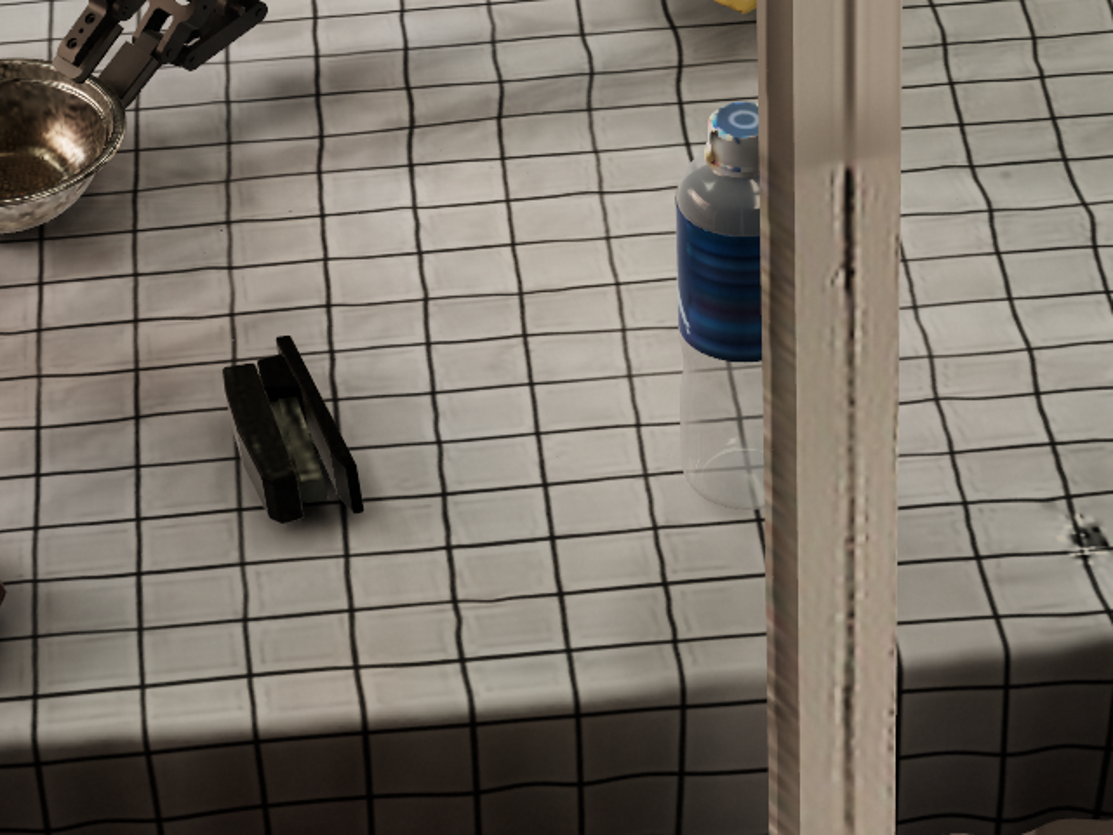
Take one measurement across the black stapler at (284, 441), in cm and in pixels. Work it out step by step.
Physical span ≈ 4.8 cm
Opposite edges: (243, 463), (332, 418)
Span in pixels = √((332 − 243)² + (463 − 418)²) = 100 px
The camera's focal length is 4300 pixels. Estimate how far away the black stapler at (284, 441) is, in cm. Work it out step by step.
Depth = focal length × physical span / span in pixels = 4300 × 4.8 / 100 = 206.4 cm
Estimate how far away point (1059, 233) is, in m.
2.156
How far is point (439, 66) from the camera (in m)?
2.303
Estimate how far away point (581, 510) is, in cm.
200.6
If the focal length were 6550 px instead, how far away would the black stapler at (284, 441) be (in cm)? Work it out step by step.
Depth = focal length × physical span / span in pixels = 6550 × 4.8 / 100 = 314.4 cm
